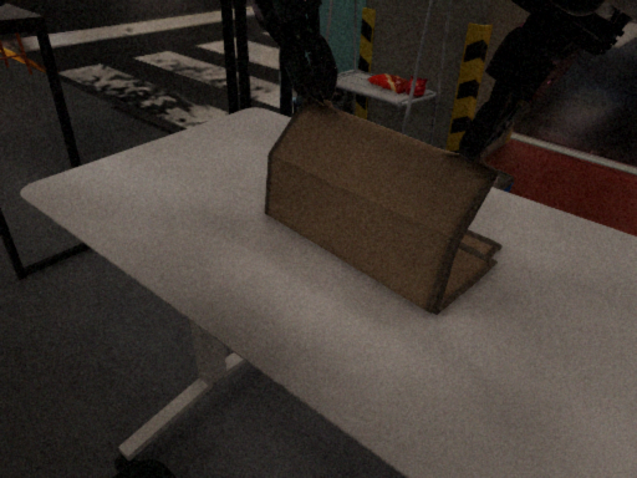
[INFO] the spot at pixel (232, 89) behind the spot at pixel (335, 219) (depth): 1.7m.
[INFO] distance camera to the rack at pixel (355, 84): 2.5m.
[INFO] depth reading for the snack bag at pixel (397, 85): 2.4m.
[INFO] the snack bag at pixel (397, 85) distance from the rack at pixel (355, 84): 0.2m.
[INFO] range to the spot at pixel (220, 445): 1.3m.
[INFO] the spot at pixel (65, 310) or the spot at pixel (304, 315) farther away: The spot at pixel (65, 310).
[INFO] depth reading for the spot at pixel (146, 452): 1.3m.
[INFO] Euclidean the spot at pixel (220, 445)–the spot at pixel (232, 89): 1.7m.
